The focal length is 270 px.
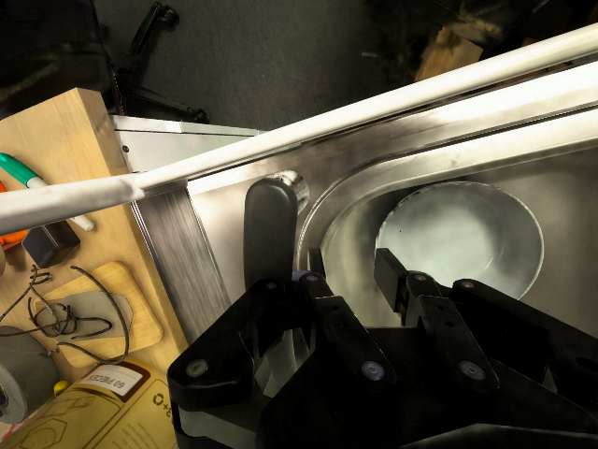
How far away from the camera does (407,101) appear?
0.15m

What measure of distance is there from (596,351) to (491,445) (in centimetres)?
8.0

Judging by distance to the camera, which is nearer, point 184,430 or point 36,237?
point 184,430

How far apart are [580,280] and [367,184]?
13.27 inches

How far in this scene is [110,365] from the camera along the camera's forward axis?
14.25 inches

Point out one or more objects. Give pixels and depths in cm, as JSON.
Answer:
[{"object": "black charger", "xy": [48, 248], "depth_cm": 31.3}, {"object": "faucet", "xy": [264, 243], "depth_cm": 11.7}]

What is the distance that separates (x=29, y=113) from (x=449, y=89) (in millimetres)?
413

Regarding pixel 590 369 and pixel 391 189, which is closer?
pixel 590 369

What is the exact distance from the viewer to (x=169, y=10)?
1074 millimetres

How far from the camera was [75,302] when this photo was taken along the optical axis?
0.35 m

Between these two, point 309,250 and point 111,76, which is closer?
point 309,250

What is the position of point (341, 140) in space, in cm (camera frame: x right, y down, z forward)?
(3.6, -7.1, 23.0)

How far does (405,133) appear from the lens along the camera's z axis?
0.710ft

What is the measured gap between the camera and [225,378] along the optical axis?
7.1cm

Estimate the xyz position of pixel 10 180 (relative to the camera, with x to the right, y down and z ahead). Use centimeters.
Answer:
(-35.8, -5.5, 33.6)

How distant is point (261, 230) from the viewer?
115 mm

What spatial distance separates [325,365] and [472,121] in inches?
8.30

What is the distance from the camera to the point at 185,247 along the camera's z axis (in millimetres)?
267
